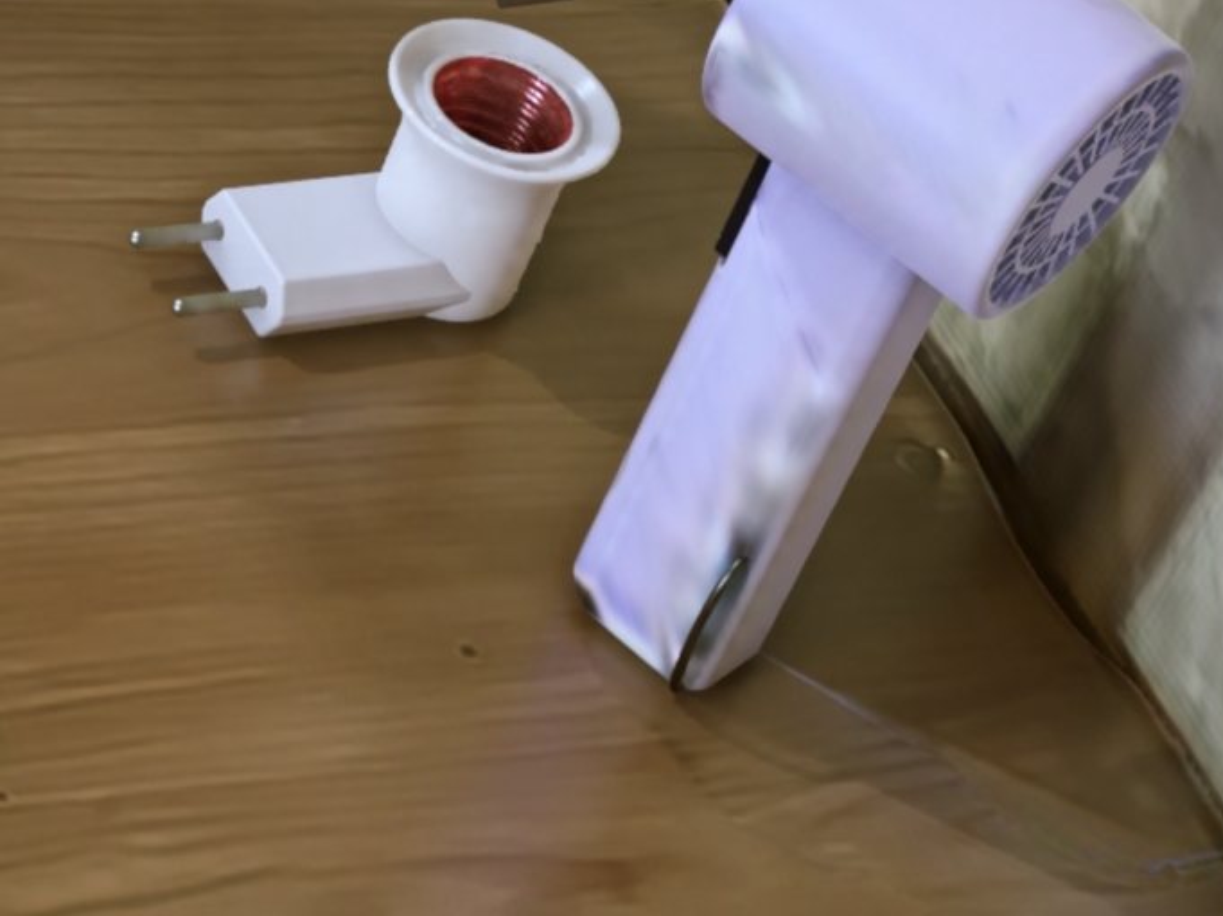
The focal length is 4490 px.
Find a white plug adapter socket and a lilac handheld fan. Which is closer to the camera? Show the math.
White plug adapter socket: pixel (500, 176), depth: about 82.0 cm
Lilac handheld fan: pixel (888, 124), depth: about 70.7 cm
Compare the depths: 70.7 < 82.0
Answer: lilac handheld fan
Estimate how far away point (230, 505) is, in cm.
79.2
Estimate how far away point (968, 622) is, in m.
0.839
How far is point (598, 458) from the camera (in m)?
0.837
